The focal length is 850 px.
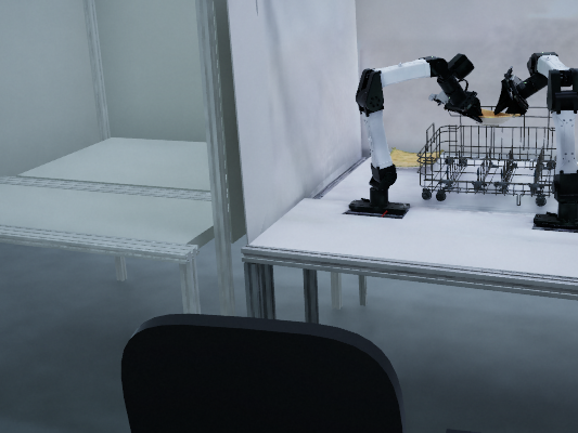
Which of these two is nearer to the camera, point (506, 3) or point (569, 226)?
point (569, 226)

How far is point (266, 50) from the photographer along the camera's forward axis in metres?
2.658

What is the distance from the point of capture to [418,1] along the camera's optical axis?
340.4 centimetres

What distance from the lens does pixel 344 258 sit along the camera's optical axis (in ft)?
8.099

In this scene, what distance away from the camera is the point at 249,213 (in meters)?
2.606

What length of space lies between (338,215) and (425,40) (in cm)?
101.2

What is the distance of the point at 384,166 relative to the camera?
2.805 m

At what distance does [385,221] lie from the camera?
2759mm

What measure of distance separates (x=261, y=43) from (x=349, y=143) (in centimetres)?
99.3

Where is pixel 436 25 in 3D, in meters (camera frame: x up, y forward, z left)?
(0.767, 3.406, -0.591)

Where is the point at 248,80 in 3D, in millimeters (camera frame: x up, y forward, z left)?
(408, 2546, 120)

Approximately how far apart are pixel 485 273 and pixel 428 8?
4.808 feet

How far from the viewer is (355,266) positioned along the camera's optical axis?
8.097ft

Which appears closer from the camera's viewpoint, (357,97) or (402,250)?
(402,250)

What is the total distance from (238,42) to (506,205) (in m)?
1.072

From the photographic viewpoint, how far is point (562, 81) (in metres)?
2.639

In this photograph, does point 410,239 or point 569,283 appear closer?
point 569,283
